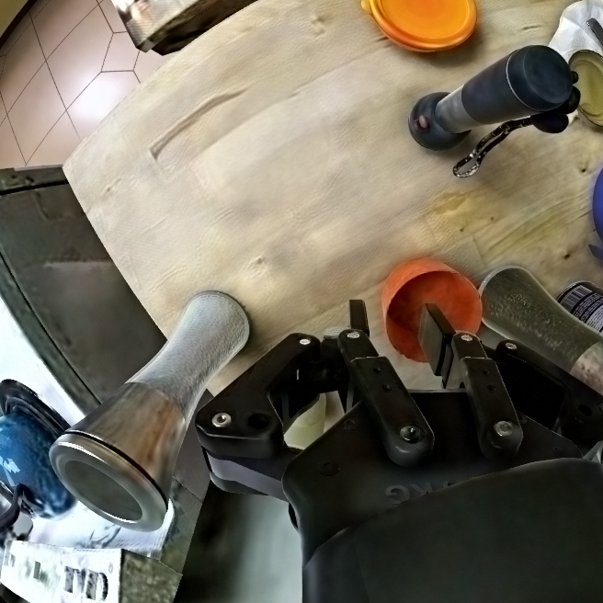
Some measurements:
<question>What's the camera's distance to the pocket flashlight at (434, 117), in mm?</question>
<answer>171</answer>
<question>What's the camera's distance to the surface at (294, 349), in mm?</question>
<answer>114</answer>
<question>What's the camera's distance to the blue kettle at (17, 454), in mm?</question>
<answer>315</answer>
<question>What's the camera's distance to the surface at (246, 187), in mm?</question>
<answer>247</answer>
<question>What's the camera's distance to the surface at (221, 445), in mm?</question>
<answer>77</answer>
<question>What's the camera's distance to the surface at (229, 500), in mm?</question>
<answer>581</answer>
